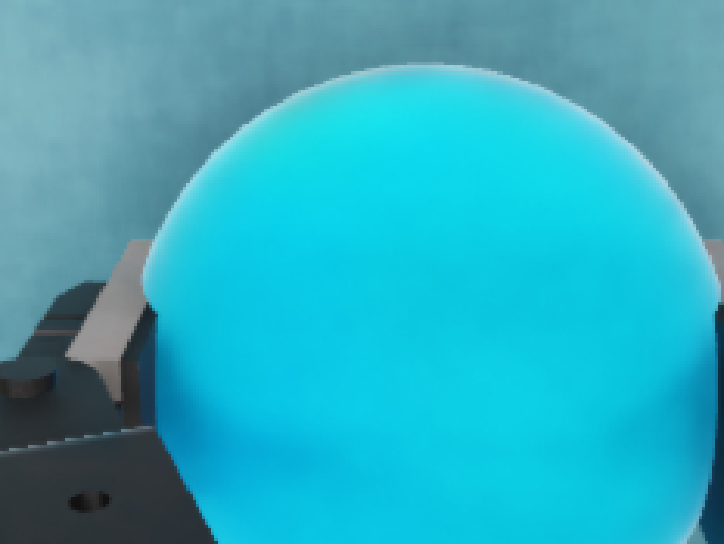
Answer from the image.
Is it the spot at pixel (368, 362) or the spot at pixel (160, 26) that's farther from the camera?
spot at pixel (160, 26)
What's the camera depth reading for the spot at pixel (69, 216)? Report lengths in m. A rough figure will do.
0.17
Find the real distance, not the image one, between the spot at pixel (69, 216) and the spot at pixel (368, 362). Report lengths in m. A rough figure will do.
0.07
